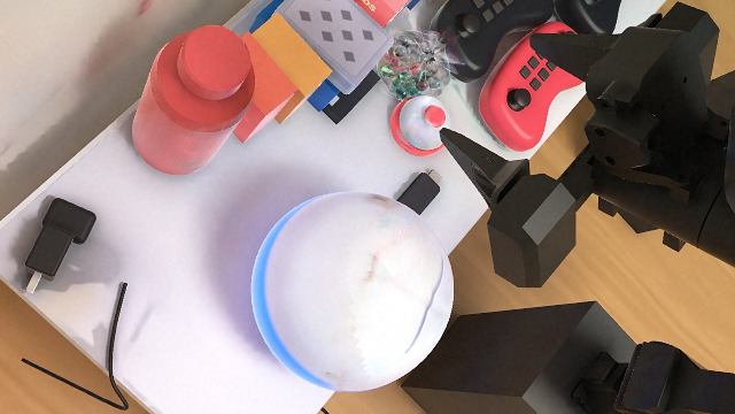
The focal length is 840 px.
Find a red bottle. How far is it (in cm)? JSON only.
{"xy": [177, 119], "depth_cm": 63.5}
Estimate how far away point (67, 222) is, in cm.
72.1
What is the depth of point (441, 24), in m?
0.876
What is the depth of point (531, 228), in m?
0.422
